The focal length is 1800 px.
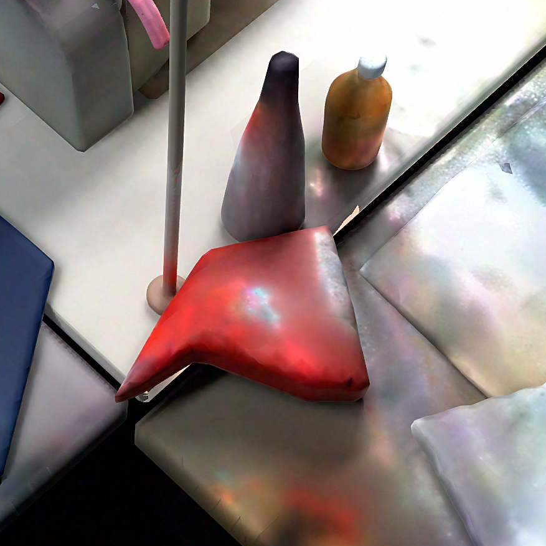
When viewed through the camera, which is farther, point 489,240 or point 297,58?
point 489,240

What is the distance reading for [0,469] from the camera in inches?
77.44

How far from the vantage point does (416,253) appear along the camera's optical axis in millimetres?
2147

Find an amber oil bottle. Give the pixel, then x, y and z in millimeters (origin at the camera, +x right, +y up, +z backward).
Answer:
(371, 103), at (112, 193, -2055)

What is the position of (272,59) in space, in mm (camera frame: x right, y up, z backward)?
(-1, 227, -1915)

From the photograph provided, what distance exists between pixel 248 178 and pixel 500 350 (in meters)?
0.36

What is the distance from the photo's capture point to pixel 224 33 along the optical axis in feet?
7.44

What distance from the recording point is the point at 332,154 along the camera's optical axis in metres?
2.16

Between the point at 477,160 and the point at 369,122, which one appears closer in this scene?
the point at 369,122

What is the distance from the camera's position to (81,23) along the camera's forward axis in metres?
2.01

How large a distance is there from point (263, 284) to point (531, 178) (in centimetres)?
39.6

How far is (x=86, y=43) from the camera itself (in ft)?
6.64

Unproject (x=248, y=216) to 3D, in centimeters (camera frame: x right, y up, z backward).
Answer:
(-2.9, 6.5, -206.4)

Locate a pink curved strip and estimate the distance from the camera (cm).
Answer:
(140, 3), 199.7 cm

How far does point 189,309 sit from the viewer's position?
2011 mm

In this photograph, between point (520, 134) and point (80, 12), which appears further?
point (520, 134)

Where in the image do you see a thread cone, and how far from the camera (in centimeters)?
(269, 134), 197.0 centimeters

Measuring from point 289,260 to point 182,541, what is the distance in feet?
2.58

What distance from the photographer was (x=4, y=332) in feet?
6.68

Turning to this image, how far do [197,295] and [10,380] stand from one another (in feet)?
0.75

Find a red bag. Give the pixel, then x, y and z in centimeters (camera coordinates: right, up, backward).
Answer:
(275,333), at (0.3, -6.7, -200.7)
